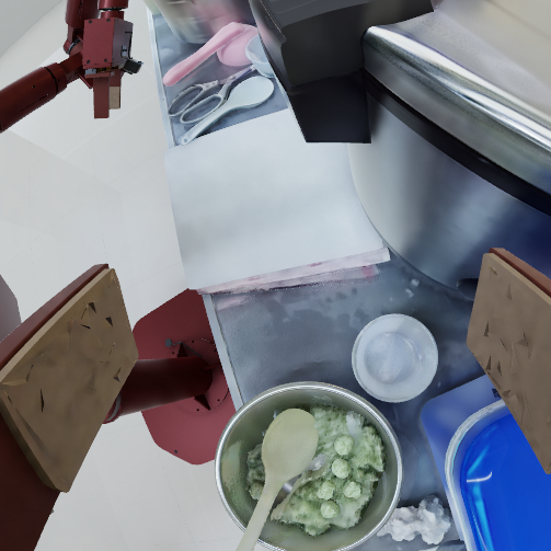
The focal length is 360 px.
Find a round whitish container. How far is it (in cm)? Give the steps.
Position in the image: (406, 352)
Opposite edges: (394, 314), (394, 401)
Apparent span = 401 - 314 = 87 px
Physical span ≈ 10.0 cm
Distance = focal length · physical span / apparent span = 360 · 10.0 / 87 = 41.4 cm
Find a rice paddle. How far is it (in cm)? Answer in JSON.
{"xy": [244, 95], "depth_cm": 50.6}
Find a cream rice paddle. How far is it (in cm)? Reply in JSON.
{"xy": [290, 438], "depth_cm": 41.6}
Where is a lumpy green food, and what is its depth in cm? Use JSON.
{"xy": [298, 511], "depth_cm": 40.4}
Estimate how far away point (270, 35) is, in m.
0.141
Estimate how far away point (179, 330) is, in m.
1.183
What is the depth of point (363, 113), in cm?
19.9
